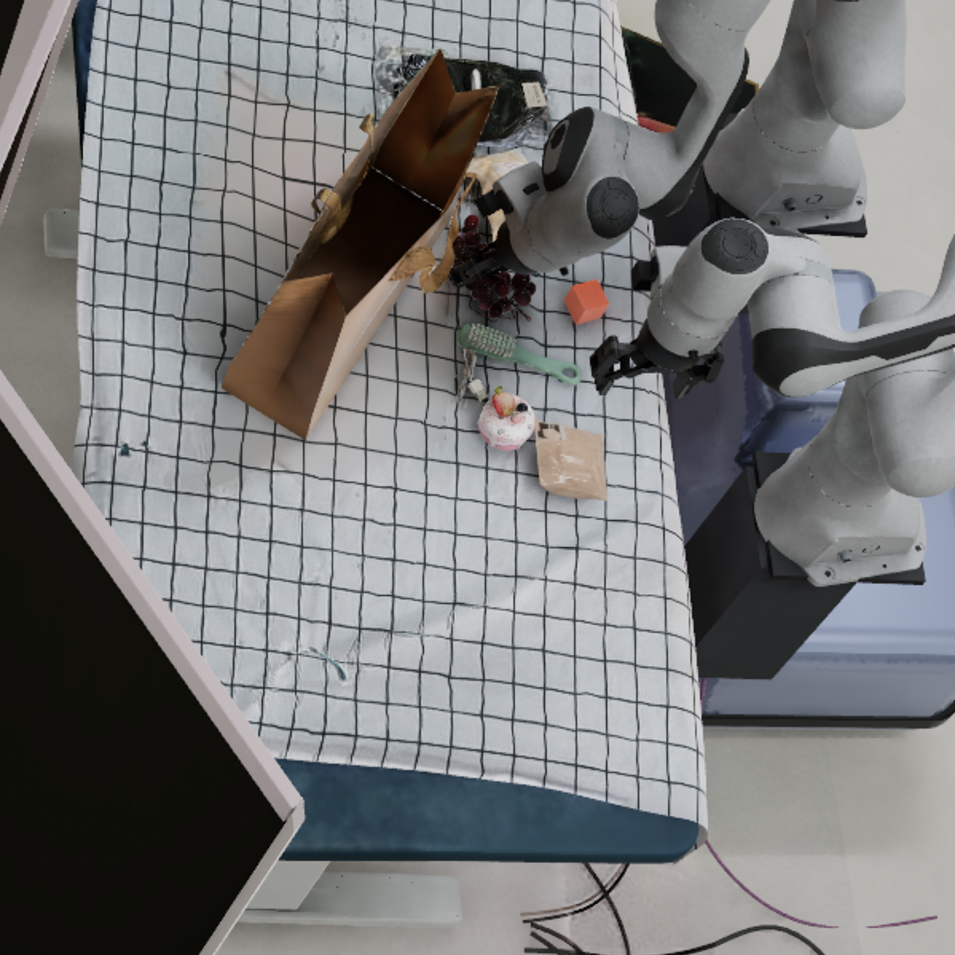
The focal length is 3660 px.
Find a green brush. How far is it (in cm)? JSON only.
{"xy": [490, 341], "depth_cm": 452.9}
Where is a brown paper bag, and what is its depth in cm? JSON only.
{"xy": [314, 356], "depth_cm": 429.6}
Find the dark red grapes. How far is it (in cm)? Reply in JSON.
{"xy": [520, 282], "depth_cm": 455.8}
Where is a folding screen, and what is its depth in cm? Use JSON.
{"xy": [42, 815], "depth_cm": 348.8}
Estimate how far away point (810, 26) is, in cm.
447.2
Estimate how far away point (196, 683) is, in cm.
305.4
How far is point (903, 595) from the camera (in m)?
4.94
